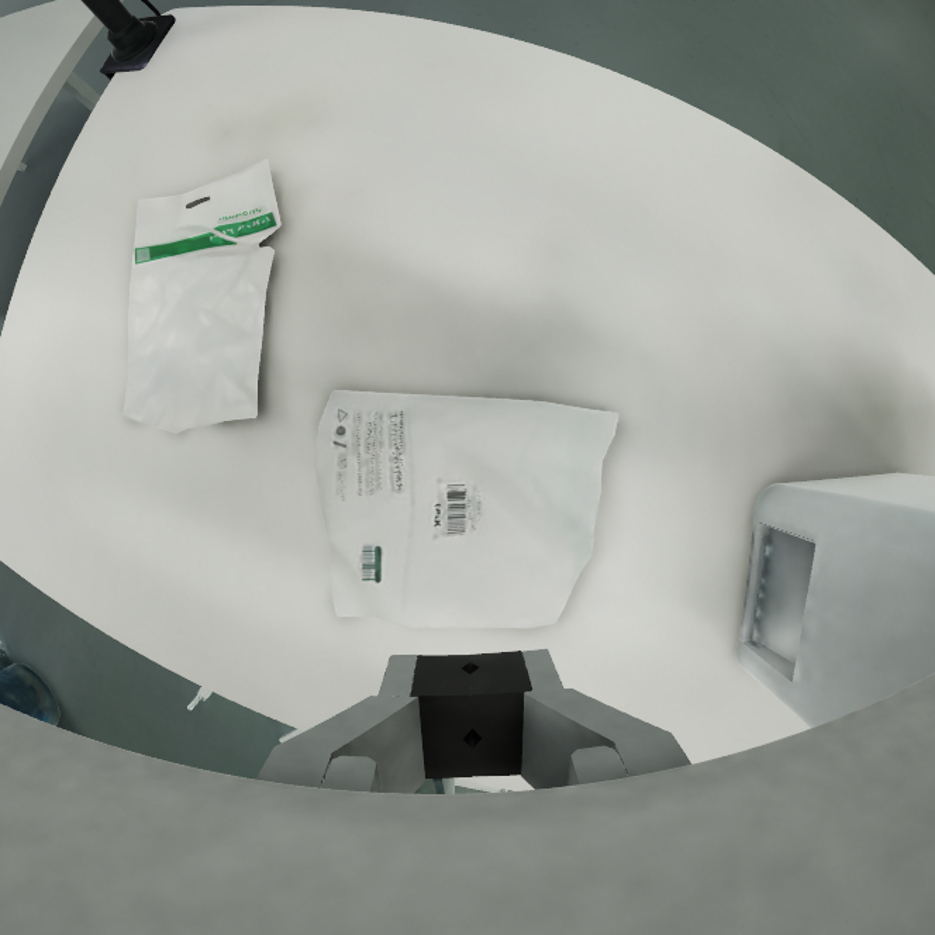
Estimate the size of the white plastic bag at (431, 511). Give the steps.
Physical size ~ 18.3 cm
Edges: (321, 506), (595, 520)
Apparent size = sqrt((595 - 321)**2 + (520 - 506)**2) = 274 px
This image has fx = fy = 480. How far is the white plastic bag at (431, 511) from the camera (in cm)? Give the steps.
Depth = focal length * physical size / apparent size = 480 * 18.3 / 274 = 32.1 cm
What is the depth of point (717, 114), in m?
1.01
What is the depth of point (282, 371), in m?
0.32
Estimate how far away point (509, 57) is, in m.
0.30
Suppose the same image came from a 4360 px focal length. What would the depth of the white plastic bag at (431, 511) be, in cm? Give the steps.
Depth = focal length * physical size / apparent size = 4360 * 18.3 / 274 = 291.2 cm
